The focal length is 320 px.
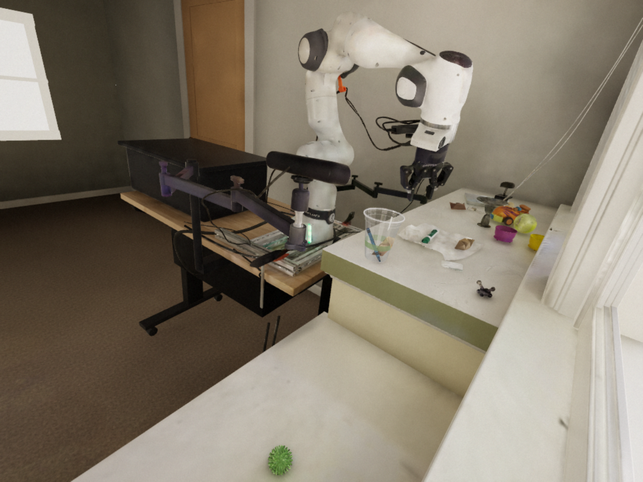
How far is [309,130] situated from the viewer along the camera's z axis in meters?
2.150

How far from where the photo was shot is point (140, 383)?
1.616 m

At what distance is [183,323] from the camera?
2055 millimetres

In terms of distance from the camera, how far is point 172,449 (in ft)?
1.700

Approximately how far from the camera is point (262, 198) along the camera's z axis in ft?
5.389

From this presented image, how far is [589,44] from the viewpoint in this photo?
119.5cm

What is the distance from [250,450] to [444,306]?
1.415ft

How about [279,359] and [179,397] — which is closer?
[279,359]

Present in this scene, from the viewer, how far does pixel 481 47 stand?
55.52 inches

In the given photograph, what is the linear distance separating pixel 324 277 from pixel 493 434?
38.41 inches

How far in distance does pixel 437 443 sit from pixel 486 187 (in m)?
1.306

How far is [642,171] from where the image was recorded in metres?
0.382

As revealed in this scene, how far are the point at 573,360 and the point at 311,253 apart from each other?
0.885m

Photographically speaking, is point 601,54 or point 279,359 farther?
point 601,54

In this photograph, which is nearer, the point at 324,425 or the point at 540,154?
the point at 324,425

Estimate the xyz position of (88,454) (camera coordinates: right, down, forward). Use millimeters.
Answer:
(-955, 876, 1290)

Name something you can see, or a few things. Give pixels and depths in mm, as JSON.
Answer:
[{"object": "yellow green ball", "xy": [524, 225], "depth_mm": 1000}, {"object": "white paper towel", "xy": [441, 239], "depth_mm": 890}, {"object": "clear plastic cup", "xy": [386, 226], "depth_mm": 682}, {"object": "green spiky ball", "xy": [281, 463], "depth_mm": 489}]

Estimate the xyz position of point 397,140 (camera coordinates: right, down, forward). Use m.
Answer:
(0.429, -0.563, 1.771)
